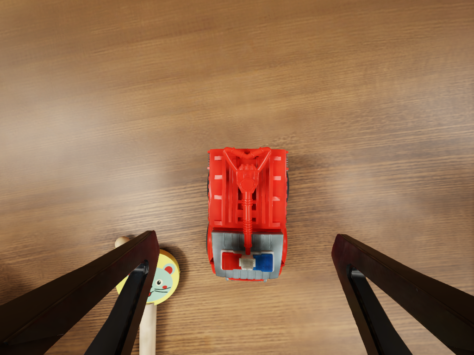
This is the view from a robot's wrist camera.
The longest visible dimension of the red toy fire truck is 3.0 inches.
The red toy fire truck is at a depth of 4.3 inches.
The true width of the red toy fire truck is 1.7 inches.
